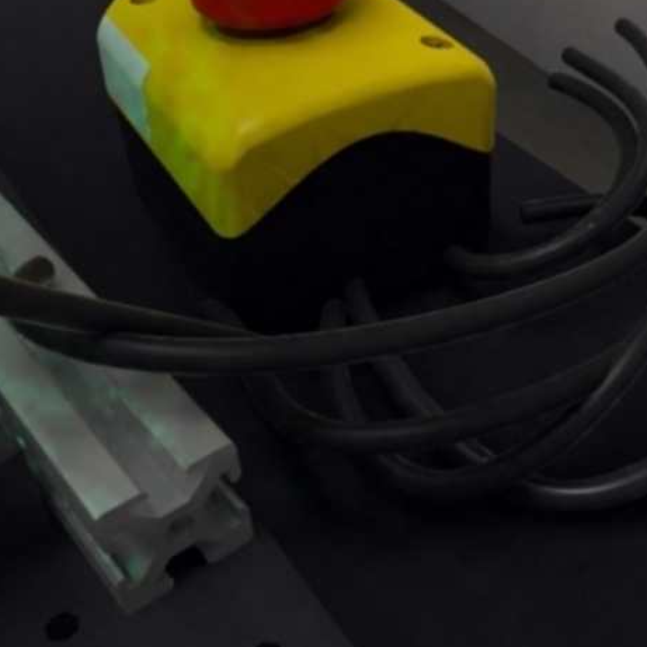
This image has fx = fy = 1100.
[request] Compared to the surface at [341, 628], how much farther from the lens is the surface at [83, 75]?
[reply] The surface at [83, 75] sits 172 mm further back.
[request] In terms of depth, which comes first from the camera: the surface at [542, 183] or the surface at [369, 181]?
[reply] The surface at [369, 181] is closer to the camera.
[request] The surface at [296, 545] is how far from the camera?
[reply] I'd say 218 mm.
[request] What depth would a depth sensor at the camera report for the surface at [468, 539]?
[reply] 215 mm from the camera.
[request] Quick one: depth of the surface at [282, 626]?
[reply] It's roughly 183 mm from the lens.
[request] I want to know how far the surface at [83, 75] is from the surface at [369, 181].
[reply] Somewhere around 168 mm.
